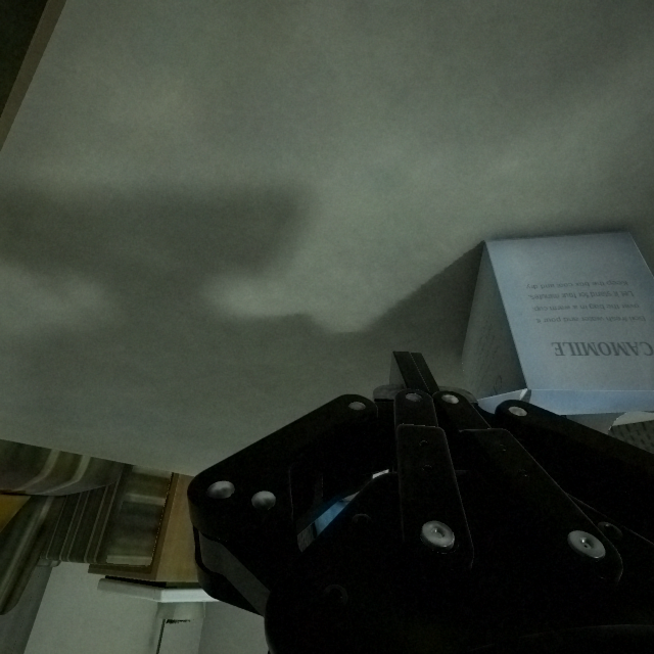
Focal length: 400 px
> How much extra distance from the camera does the spot at pixel x=60, y=449 have compared with the spot at pixel x=586, y=417 in mm? Digits only.
410
> Depth comparison between the spot at pixel x=546, y=251 and the spot at pixel x=16, y=389: which is farther?
spot at pixel x=16, y=389
> Find the difference in distance from the camera, the spot at pixel x=346, y=254 versus the spot at pixel x=148, y=46. Measure in mm. Digits only.
85
> Roughly how far is the spot at pixel x=636, y=578 from the spot at pixel x=346, y=254 in the actual scene in mm? Digits only.
174
